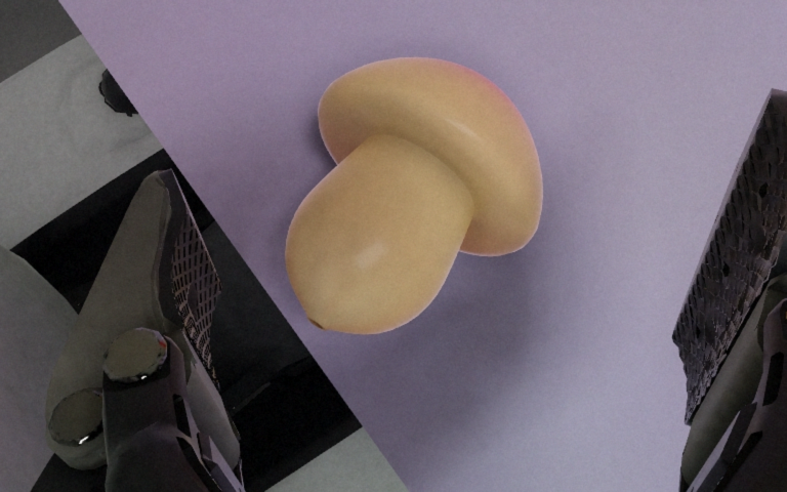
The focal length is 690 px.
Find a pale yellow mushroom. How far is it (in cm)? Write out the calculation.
Position in the image: (470, 176)
Opposite edges: (388, 331), (453, 62)
Span in the image = sqrt((453 - 388)^2 + (331 - 62)^2) = 277 px
Real span ≈ 6.7 cm
Depth = focal length * real span / span in the image = 690 * 6.7 / 277 = 16.7 cm
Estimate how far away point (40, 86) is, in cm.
63.0
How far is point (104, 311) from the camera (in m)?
0.10
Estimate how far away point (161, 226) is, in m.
0.11
